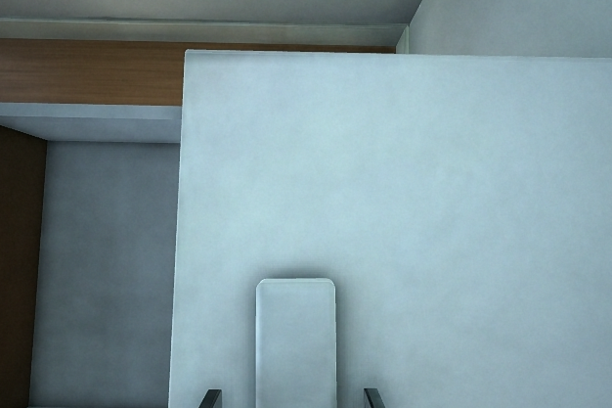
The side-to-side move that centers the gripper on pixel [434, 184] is 81 mm to the right.
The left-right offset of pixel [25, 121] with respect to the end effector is 209 mm to the left.
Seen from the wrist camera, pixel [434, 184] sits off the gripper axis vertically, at 117 mm up.
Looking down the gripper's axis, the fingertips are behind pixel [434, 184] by 7 mm.
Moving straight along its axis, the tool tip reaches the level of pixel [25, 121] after 66 mm.
